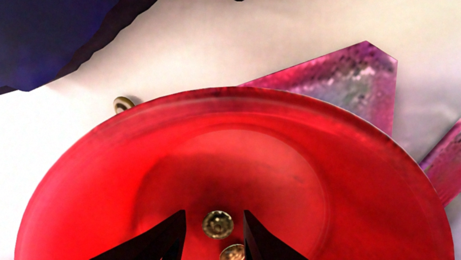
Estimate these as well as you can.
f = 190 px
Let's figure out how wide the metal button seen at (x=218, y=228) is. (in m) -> around 0.019 m
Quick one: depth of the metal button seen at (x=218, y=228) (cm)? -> around 10.9 cm
